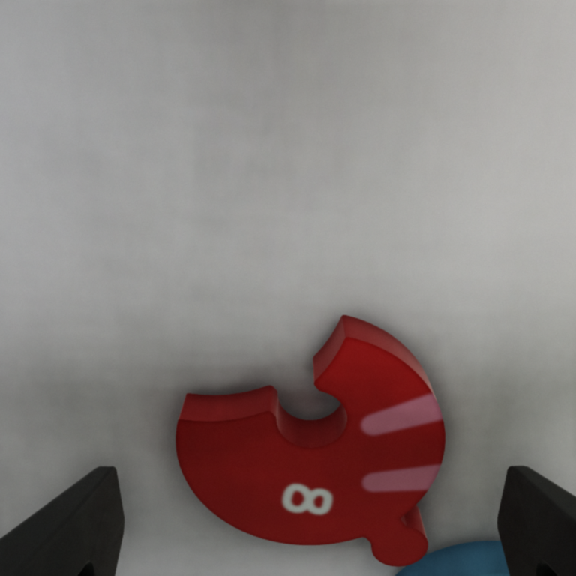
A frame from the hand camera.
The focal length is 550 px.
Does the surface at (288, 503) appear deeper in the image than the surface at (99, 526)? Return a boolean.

true

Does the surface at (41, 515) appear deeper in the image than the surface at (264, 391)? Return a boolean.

false

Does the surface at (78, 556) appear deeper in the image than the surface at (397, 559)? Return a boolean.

false

